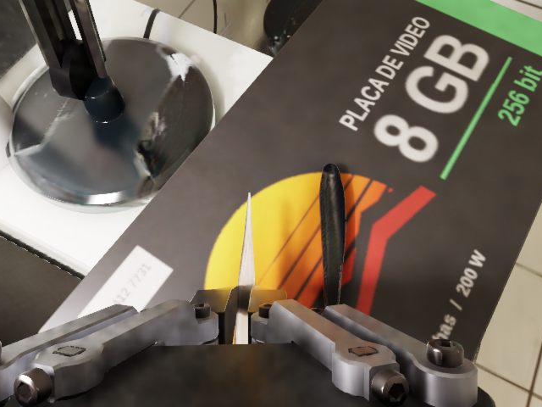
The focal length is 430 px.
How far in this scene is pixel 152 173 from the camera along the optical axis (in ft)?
0.982

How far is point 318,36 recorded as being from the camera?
27.1 centimetres

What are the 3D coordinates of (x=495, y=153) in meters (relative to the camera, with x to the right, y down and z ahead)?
(0.124, -0.028, 0.237)

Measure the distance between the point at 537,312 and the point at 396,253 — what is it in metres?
1.161

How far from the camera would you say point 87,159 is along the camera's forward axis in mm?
302

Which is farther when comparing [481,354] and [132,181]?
[481,354]

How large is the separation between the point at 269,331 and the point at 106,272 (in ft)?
0.410

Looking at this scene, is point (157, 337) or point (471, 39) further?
point (471, 39)

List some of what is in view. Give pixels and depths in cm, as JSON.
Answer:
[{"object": "black brush", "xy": [336, 199], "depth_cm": 21.8}, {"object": "black desk lamp", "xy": [135, 119], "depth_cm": 31.6}]

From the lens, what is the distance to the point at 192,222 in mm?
217

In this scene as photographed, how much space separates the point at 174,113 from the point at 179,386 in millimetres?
270

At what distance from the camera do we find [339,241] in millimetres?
208

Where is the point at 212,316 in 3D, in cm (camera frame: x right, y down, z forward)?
(-1.6, 3.1, 11.6)

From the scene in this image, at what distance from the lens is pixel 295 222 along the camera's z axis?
218 millimetres

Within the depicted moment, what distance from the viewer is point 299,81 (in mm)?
256

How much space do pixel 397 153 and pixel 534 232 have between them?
122.1 centimetres

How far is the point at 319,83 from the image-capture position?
0.256 m

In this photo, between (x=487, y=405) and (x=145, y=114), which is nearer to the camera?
(x=487, y=405)
